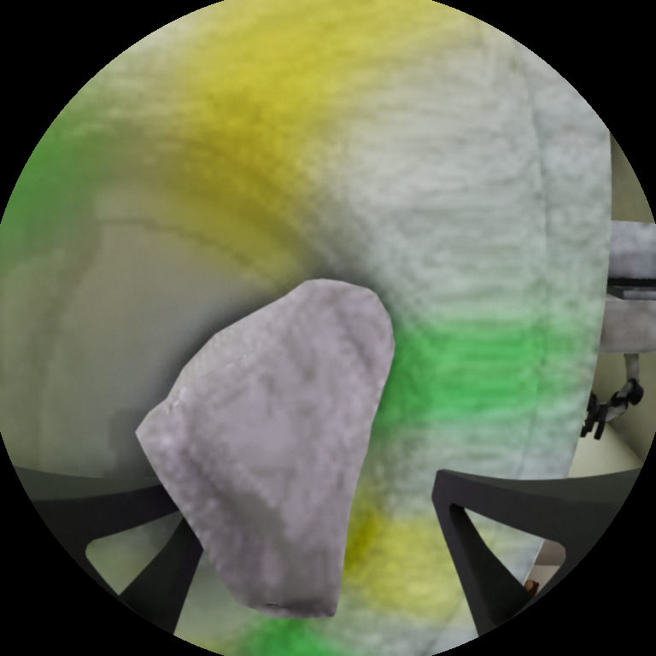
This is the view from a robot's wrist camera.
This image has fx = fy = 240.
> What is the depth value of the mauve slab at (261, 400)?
Around 53 mm.
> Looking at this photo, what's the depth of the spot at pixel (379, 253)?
Around 127 mm.
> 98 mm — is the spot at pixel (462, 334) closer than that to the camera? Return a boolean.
False
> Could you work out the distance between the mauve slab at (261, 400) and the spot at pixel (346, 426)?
Around 48 mm.
